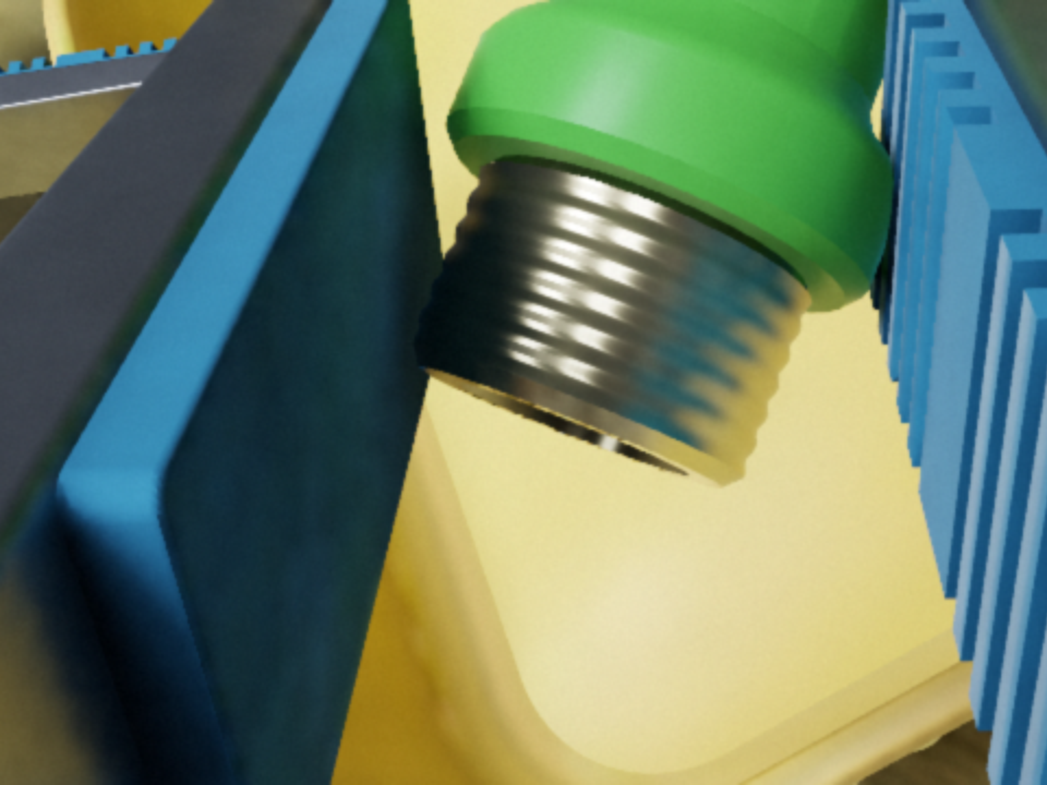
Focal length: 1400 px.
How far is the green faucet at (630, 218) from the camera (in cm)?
7.7
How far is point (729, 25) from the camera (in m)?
0.073
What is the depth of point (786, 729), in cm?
21.5
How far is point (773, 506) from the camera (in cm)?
23.0
